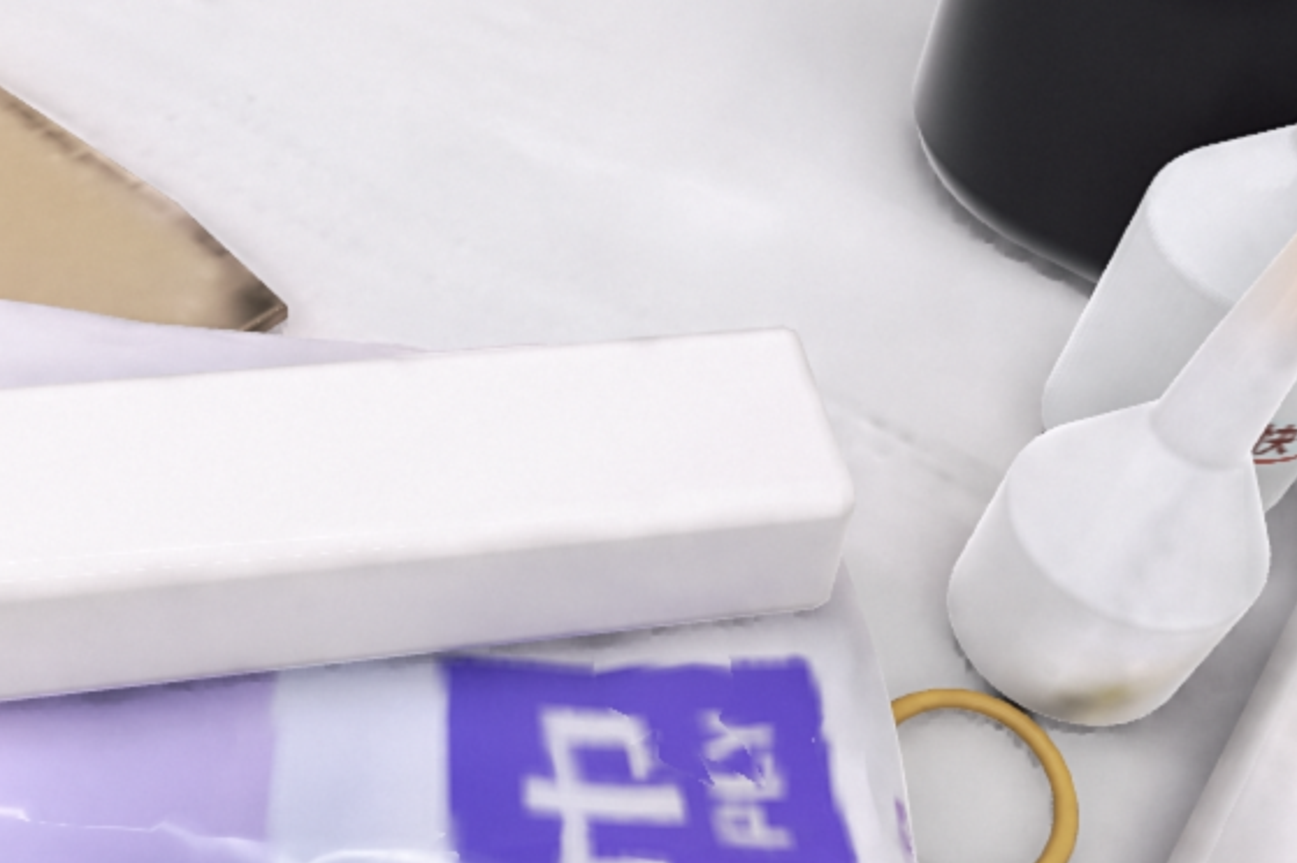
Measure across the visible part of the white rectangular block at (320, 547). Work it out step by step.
Real span ≈ 3.0 cm
Edge pixels: (306, 364), (330, 663)
Span in the image = √((330 − 306)² + (663 − 364)²) = 300 px
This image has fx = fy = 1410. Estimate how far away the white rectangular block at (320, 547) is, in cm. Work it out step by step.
Distance from the camera = focal length × real span ÷ span in the image = 1410 × 3.0 ÷ 300 = 14.1 cm
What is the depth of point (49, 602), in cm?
12.9
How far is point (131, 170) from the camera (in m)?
0.289
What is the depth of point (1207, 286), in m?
0.216
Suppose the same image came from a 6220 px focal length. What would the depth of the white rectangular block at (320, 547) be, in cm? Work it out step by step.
Distance from the camera = focal length × real span ÷ span in the image = 6220 × 3.0 ÷ 300 = 62.2 cm
